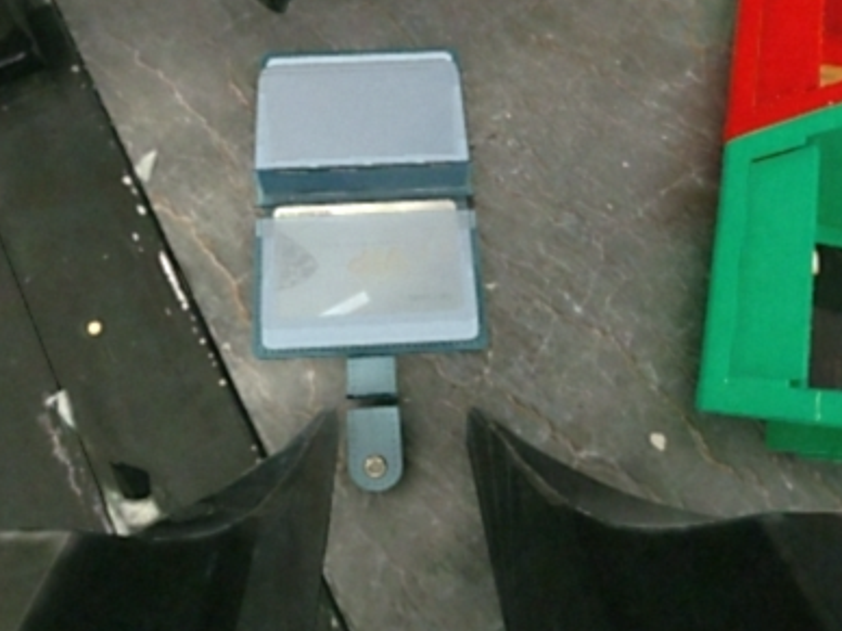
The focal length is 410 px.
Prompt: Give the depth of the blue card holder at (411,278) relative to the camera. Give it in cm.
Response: 18.7 centimetres

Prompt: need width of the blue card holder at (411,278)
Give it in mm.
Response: 103 millimetres

